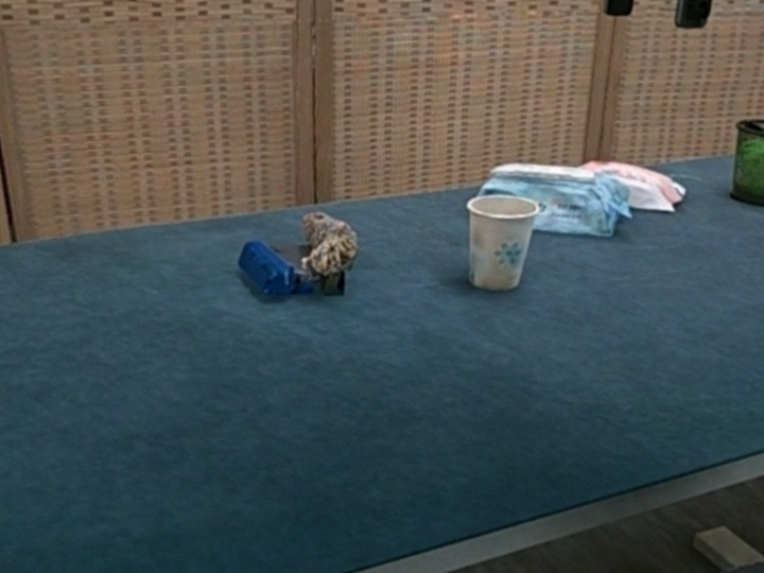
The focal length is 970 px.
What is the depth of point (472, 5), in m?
1.56
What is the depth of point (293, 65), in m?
1.55
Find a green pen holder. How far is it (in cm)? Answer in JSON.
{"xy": [763, 181], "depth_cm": 129.8}
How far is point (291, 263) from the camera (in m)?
1.00
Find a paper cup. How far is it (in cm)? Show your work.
Location: (503, 227)
Edges: (502, 196), (502, 289)
Apparent size = 289 − 196 = 93 px
True size ≈ 10.1 cm
Distance from the camera = focal length × true size / apparent size = 970 × 10.1 / 93 = 105.3 cm
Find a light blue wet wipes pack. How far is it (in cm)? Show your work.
Location: (558, 200)
Edges: (479, 192), (627, 204)
Apparent size = √((627 − 479)² + (204 − 192)²) = 148 px
True size ≈ 18.0 cm
Distance from the camera = focal length × true size / apparent size = 970 × 18.0 / 148 = 118.0 cm
